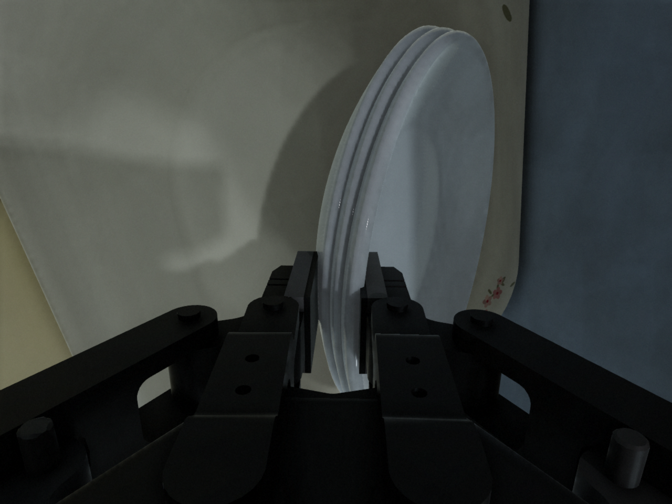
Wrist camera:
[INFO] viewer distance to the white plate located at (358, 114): 14 centimeters
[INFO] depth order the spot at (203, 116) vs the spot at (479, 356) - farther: the spot at (203, 116)
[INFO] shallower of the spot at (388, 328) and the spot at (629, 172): the spot at (388, 328)
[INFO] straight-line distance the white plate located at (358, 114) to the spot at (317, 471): 10 centimeters
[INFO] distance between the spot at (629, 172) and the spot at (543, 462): 20 centimeters
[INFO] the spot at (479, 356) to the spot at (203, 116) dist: 13 centimeters
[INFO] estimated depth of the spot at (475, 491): 5 centimeters
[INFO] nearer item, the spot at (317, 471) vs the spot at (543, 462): the spot at (317, 471)
